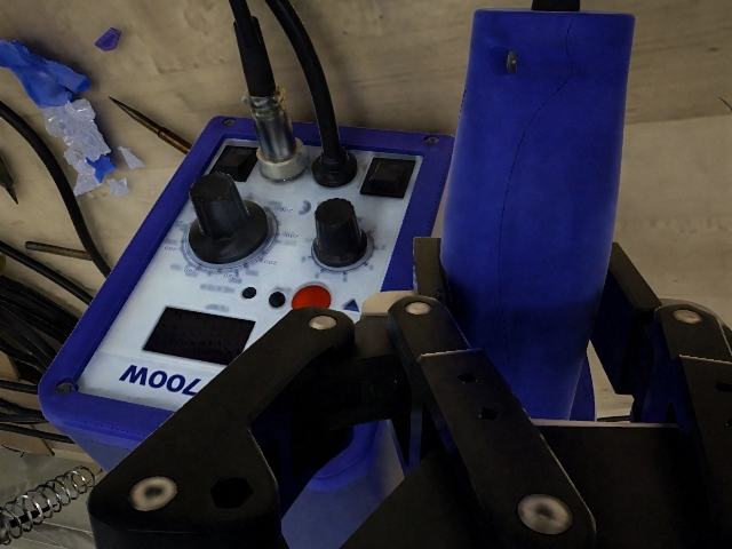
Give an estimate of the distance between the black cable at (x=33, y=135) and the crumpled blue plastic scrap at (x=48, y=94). 41 mm
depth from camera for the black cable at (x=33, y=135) 306 mm
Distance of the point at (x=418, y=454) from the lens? 109 mm
